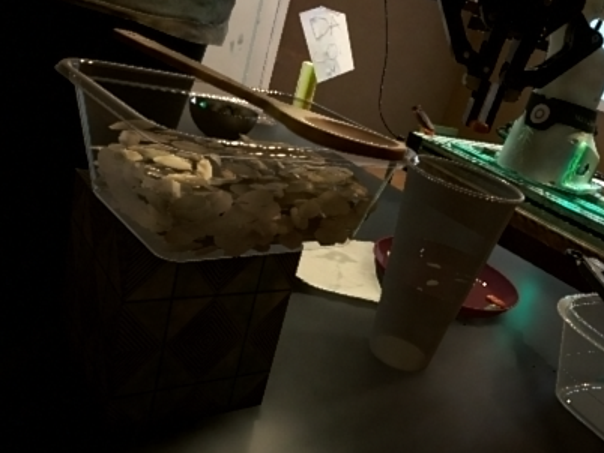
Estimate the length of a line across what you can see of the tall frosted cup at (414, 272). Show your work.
Real size ~ 18.5 cm
Opposite edges: (370, 349), (474, 168)
Size in pixels = sqrt((474 - 370)**2 + (349 - 168)**2) = 209 px
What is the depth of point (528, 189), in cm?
96.9
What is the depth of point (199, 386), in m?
0.363
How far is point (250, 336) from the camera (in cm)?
37.0
